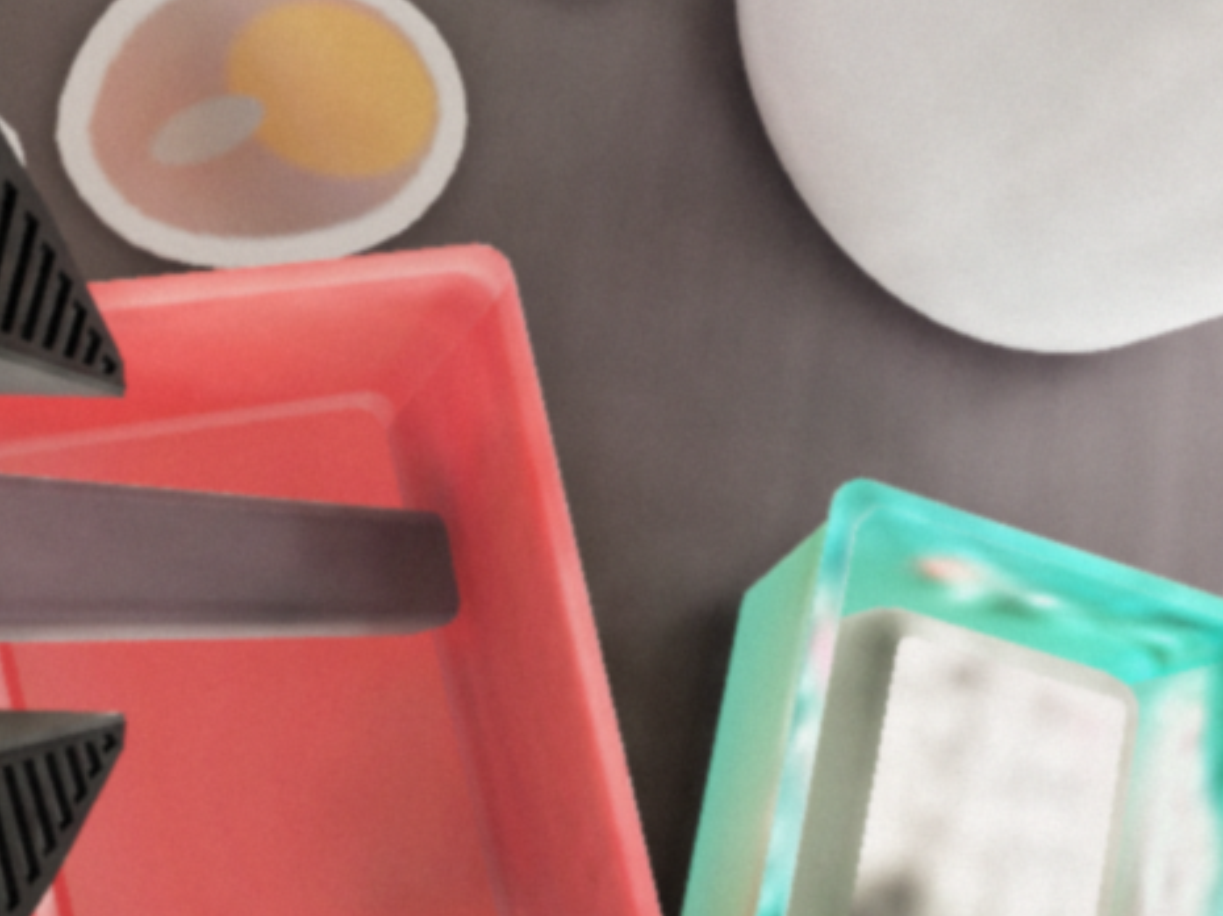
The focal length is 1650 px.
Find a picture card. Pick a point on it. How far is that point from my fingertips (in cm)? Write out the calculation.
Where the fingertips would meet: pixel (18, 553), depth: about 20.1 cm
Picture card: pixel (280, 132), depth: about 30.0 cm
Forward = object depth - fingertip depth = 30.0 - 20.1 = 9.9 cm
Right of the fingertips: about 0.8 cm
Down from the fingertips: about -8.5 cm
Distance = sqrt(forward^2 + right^2 + down^2) = sqrt(9.9^2 + 0.8^2 + (-8.5)^2) = 13.1 cm
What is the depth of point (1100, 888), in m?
0.304
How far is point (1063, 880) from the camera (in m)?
0.300
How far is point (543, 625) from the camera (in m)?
0.263
